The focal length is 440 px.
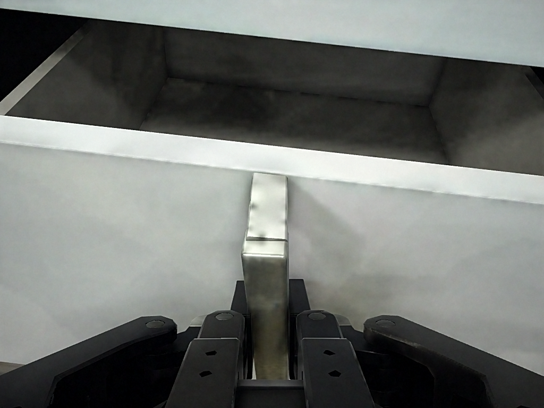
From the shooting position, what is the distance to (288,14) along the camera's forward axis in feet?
0.648

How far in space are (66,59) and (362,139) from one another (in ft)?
0.863

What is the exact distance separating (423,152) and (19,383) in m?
0.383

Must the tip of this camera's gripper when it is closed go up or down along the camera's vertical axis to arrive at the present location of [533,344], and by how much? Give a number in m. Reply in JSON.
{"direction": "down", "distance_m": 0.021}

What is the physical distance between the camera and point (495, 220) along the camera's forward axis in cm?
14.3

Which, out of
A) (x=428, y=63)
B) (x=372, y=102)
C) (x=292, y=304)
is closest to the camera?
(x=292, y=304)

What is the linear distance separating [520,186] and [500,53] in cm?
9.0

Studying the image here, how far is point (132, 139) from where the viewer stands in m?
0.146

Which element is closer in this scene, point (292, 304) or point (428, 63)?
point (292, 304)

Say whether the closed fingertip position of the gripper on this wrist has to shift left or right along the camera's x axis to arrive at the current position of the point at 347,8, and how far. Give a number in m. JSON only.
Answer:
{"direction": "right", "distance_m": 0.034}

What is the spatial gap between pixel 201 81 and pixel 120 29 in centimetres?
14.7

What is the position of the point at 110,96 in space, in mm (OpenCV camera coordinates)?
(-123, -82, 332)

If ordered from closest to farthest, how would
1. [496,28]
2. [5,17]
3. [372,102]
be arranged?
[496,28], [5,17], [372,102]

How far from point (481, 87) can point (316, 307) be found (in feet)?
0.851

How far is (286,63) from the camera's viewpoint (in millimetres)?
457

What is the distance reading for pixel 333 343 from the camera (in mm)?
100

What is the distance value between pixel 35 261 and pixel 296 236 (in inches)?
4.40

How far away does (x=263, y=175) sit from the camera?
138mm

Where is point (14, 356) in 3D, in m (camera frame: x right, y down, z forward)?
(-0.146, 0.086, 0.247)

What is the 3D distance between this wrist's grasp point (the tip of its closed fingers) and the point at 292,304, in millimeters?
32

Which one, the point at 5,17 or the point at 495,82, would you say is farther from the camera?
the point at 495,82

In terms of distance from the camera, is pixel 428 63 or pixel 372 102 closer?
pixel 428 63

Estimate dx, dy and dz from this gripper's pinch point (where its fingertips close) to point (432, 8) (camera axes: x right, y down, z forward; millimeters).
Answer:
(70, -125, 18)

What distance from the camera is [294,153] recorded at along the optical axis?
0.146 metres

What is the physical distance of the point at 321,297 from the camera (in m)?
0.181

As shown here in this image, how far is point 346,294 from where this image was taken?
0.582 ft

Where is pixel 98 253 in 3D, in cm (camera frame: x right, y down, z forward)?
(-7.0, 2.0, 17.5)
